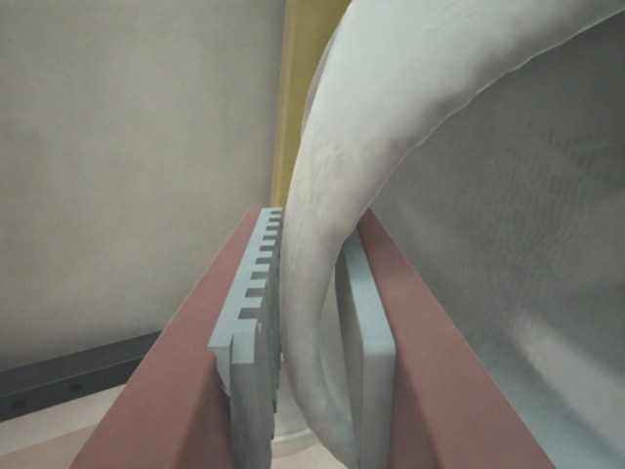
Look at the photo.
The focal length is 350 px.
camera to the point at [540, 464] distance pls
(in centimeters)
Looks like 2.1 cm.
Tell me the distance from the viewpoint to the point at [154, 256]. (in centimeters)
26.9 cm, roughly.
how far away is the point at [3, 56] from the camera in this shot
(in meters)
0.177 m, roughly.
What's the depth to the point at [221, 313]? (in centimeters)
Depth: 3.6 cm.
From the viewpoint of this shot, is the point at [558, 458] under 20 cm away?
Yep.
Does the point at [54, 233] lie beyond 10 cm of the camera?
Yep.
